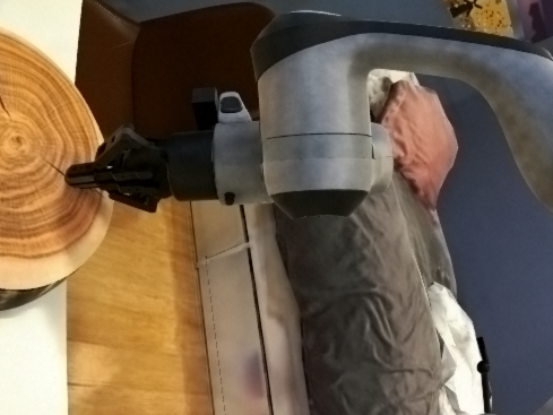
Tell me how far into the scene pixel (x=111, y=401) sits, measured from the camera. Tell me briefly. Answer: Roughly 140 centimeters from the viewpoint.
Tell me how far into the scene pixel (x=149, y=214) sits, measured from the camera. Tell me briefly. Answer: Roughly 192 centimeters from the viewpoint.
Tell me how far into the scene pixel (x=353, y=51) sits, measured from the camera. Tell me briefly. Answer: Roughly 39 centimeters from the viewpoint.
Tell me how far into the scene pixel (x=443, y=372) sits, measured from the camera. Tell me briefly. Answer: Roughly 168 centimeters from the viewpoint.
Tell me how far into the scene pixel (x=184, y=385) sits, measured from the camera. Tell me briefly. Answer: Roughly 172 centimeters from the viewpoint.
